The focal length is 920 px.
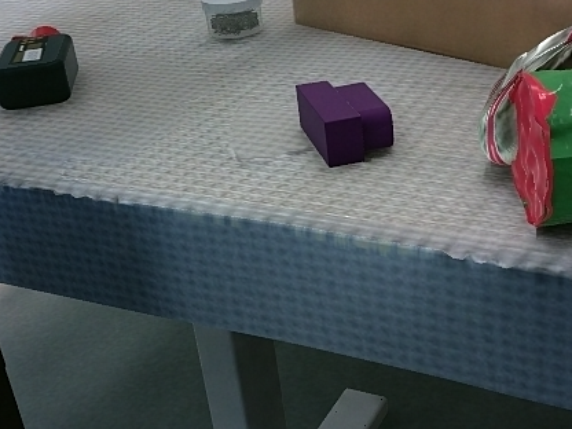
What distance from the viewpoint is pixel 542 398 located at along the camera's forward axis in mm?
409

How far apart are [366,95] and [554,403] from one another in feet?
0.643

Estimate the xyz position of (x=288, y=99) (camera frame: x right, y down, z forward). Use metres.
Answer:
(0.001, -0.073, 0.587)

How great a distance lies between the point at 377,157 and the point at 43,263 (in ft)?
0.667

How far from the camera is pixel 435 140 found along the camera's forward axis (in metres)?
0.505

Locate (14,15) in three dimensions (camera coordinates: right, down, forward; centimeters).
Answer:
(-24.7, -18.1, 85.2)

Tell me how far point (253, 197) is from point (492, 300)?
0.445 feet

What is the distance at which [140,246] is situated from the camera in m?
0.492

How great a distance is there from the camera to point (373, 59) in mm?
636

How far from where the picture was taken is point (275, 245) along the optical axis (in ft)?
1.467

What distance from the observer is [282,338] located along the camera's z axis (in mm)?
478

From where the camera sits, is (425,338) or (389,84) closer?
(425,338)

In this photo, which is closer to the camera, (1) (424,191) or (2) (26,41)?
(1) (424,191)

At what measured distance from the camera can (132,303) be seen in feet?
1.703

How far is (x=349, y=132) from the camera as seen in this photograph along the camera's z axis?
0.480m

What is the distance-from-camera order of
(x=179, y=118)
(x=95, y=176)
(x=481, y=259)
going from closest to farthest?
1. (x=481, y=259)
2. (x=95, y=176)
3. (x=179, y=118)

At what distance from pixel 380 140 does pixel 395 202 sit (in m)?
0.057
